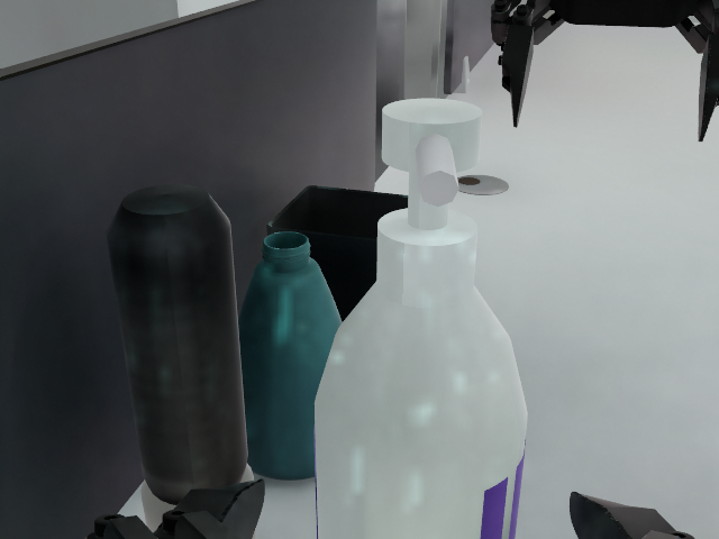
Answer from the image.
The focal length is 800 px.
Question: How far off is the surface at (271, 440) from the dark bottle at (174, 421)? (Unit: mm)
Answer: Approximately 112 mm.

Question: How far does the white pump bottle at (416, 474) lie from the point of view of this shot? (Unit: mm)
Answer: Approximately 236 mm.

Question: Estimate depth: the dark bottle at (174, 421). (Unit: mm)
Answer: Approximately 353 mm.

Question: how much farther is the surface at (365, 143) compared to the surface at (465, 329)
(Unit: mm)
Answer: Approximately 567 mm.

